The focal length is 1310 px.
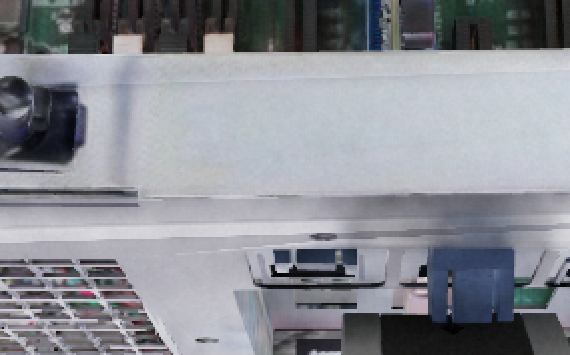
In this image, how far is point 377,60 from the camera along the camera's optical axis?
0.492 ft

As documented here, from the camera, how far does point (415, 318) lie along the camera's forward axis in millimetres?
173

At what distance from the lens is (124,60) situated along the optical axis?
15.1cm

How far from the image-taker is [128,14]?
314 millimetres

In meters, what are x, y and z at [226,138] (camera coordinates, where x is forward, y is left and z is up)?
(0.149, 0.007, 0.004)

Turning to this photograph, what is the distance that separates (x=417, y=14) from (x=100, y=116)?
0.358ft

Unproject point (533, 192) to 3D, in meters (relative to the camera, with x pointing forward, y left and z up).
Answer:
(0.144, -0.027, -0.002)

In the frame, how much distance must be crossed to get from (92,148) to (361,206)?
3.1 cm

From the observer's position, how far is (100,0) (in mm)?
320

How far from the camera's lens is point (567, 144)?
14.6 cm

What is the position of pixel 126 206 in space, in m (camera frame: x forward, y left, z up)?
(0.150, 0.018, -0.003)

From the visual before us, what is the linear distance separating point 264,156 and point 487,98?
0.086 feet

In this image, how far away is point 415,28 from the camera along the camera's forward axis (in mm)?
246

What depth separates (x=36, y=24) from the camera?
12.61 inches

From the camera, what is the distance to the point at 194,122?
0.150m

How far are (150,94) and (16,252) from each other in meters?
0.032
